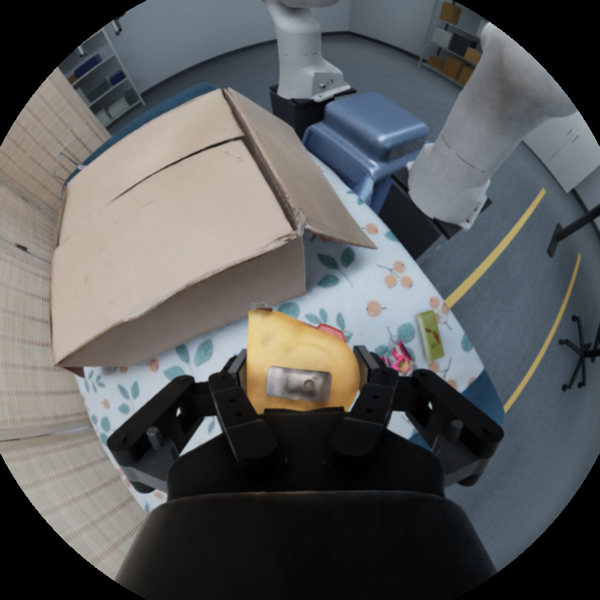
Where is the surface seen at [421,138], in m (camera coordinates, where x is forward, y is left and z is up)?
(0.429, -0.306, 0.406)

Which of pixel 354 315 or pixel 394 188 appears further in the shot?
pixel 394 188

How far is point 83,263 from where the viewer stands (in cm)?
18.2

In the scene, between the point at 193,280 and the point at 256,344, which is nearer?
the point at 256,344

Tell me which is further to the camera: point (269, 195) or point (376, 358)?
point (269, 195)

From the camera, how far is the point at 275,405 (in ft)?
0.388

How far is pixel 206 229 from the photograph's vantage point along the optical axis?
17.9 centimetres

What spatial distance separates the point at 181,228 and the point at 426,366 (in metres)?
0.368

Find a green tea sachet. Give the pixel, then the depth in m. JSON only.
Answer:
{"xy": [430, 323], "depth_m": 0.319}

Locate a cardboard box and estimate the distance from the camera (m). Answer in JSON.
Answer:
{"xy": [241, 244], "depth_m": 0.171}

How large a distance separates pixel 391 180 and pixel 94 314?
63.6cm

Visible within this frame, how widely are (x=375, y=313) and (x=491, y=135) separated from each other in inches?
12.33

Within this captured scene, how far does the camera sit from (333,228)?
0.219 meters

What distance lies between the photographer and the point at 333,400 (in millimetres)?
119

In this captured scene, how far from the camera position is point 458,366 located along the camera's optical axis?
0.307 m

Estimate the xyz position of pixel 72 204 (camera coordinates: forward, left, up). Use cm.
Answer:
(21.8, 36.2, 15.2)

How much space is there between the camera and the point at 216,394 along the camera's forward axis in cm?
8.1

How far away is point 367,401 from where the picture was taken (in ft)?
0.244

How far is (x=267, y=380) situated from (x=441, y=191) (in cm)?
39.3
